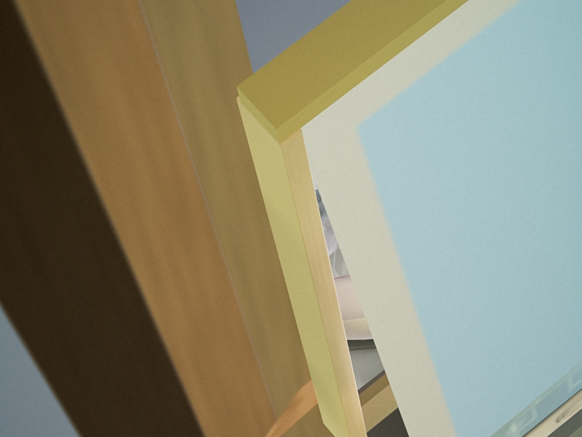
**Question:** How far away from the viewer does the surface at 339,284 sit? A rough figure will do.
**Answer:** 3.6 metres

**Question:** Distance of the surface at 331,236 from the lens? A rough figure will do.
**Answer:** 3.9 metres

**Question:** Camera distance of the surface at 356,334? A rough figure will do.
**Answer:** 3.7 metres

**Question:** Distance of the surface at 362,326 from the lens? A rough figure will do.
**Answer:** 3.7 metres

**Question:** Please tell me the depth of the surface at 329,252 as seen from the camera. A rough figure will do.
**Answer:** 3.9 metres

